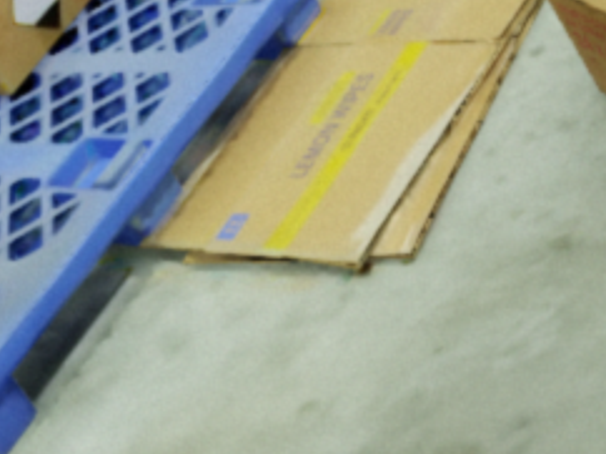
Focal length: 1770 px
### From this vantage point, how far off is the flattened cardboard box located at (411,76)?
about 2.75 metres

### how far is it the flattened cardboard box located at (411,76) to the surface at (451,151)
about 0.21 metres

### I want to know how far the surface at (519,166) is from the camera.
about 2.50 metres

